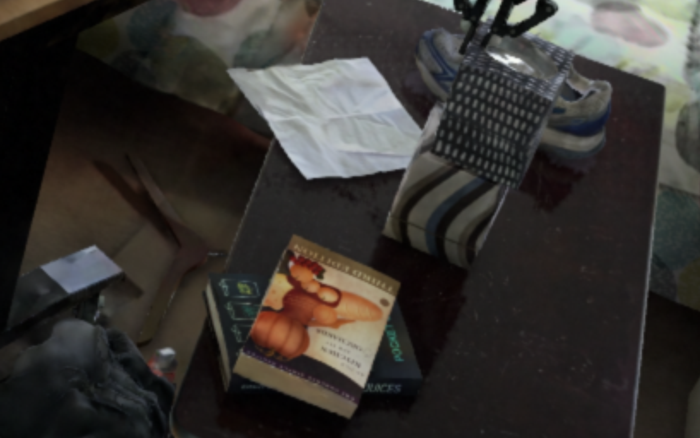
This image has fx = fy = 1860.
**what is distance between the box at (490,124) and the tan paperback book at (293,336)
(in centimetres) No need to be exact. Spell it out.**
thirty-four centimetres

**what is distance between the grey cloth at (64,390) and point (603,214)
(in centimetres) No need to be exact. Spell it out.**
ninety centimetres

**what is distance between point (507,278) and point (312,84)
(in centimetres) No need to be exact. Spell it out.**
thirty-seven centimetres

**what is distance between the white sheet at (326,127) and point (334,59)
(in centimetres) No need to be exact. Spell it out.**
fifteen centimetres

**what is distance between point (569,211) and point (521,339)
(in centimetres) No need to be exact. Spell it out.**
twenty-six centimetres

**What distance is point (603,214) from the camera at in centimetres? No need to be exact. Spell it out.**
two hundred thirty-six centimetres

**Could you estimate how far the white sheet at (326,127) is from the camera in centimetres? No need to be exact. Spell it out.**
two hundred thirty-two centimetres

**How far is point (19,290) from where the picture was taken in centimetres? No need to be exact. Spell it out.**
two hundred eighty-nine centimetres

